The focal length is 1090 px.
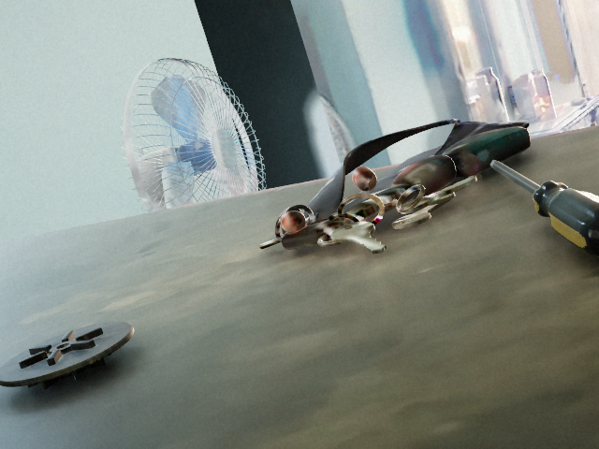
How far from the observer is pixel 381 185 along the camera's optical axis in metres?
0.597

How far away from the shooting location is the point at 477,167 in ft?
1.853

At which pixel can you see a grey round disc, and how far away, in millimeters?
[69, 351], 440 millimeters

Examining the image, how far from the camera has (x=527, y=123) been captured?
2.033ft

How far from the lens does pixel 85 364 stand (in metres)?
0.419

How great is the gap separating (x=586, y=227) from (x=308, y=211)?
19.4 cm

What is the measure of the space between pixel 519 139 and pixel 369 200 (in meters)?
0.105

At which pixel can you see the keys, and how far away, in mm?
[463, 146], 569 mm

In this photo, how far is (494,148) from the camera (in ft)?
1.866

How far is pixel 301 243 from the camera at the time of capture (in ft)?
1.726

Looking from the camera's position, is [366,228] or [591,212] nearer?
[591,212]

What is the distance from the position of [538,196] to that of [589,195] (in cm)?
3.6

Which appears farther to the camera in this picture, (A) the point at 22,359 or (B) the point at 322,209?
(B) the point at 322,209

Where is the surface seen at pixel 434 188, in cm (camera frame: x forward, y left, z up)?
(55.2, -6.8, 1.8)

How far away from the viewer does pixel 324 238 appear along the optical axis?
51.7cm

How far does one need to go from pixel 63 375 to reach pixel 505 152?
0.865ft

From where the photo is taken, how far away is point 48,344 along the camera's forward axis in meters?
0.463

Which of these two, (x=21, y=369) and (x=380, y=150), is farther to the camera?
(x=380, y=150)

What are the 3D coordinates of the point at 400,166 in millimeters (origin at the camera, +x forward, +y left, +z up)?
(647, -60, 34)
